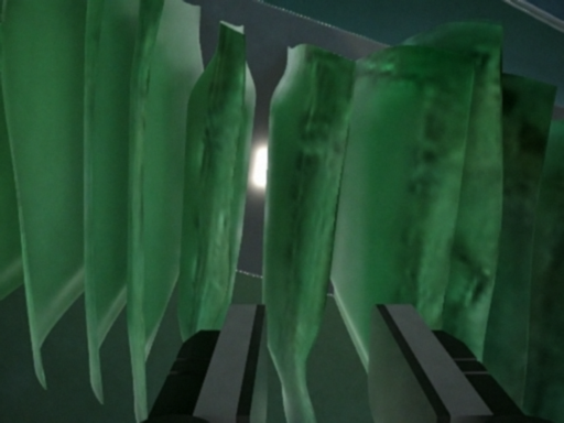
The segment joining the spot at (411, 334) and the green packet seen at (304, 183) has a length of 3.2 cm.
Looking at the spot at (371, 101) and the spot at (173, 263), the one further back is the spot at (173, 263).
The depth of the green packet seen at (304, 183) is 9.0 cm.
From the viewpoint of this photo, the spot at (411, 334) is 7.7 cm away.
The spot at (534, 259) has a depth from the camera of 10.6 cm.
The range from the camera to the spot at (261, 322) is 8.1 cm.
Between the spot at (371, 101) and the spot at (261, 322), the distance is 5.3 cm.
